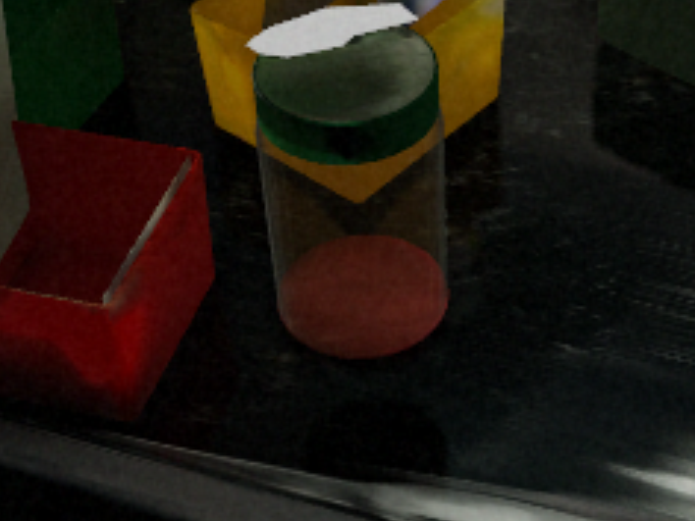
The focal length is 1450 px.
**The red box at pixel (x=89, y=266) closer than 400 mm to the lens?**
no

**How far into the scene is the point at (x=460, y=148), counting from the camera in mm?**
893 mm

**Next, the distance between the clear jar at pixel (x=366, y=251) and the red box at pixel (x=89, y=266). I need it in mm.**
194 mm

